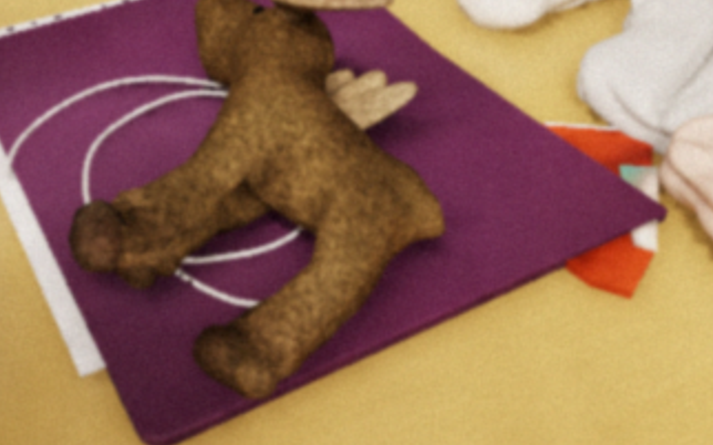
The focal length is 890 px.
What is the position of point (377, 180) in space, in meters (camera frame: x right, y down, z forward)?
(0.008, -0.017, 0.359)

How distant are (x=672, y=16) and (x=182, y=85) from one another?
0.276 metres

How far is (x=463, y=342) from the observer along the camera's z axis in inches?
14.74

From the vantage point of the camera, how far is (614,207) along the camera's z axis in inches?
16.72

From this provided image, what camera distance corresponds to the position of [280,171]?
0.366 m

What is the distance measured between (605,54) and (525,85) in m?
0.048

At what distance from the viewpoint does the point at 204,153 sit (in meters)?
0.365

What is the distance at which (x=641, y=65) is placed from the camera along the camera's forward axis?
47.1 centimetres

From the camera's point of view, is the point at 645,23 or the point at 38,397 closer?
the point at 38,397

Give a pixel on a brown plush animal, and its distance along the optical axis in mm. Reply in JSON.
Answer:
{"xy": [306, 109], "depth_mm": 375}

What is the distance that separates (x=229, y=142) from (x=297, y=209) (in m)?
0.040

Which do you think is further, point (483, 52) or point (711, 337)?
point (483, 52)

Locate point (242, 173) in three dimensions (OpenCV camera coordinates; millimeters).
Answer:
(-47, -20, 365)

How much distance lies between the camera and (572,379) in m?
0.364

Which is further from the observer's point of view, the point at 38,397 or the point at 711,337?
the point at 711,337

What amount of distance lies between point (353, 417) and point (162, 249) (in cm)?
9.7

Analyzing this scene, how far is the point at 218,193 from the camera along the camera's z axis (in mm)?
358

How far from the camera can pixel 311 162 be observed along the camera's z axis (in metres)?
0.362
